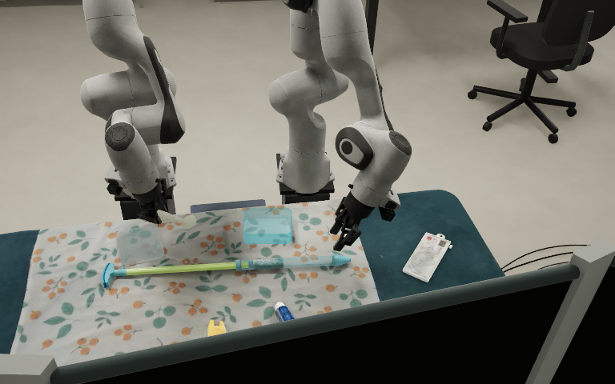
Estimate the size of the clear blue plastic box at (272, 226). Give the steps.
True size ≈ 14.4 cm
Edges: (242, 226), (292, 226)
Size in pixels = 292 − 242 = 50 px
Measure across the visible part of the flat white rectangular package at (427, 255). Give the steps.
True size ≈ 7.7 cm
Edges: (415, 248), (438, 263)
Size in pixels = √((438 − 415)² + (263 − 248)²) = 27 px
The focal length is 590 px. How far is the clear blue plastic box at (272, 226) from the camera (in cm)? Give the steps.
Distance = focal length × true size / size in pixels = 590 × 14.4 / 50 = 169.9 cm
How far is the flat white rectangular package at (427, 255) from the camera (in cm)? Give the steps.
Distance = focal length × true size / size in pixels = 590 × 7.7 / 27 = 168.3 cm
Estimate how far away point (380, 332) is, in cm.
55.5
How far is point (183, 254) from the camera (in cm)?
162.9
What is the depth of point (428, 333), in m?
0.579
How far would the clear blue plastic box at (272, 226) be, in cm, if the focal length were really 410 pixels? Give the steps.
Distance = focal length × true size / size in pixels = 410 × 14.4 / 50 = 118.1 cm
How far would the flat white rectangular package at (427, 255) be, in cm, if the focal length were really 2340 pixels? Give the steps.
Distance = focal length × true size / size in pixels = 2340 × 7.7 / 27 = 667.3 cm
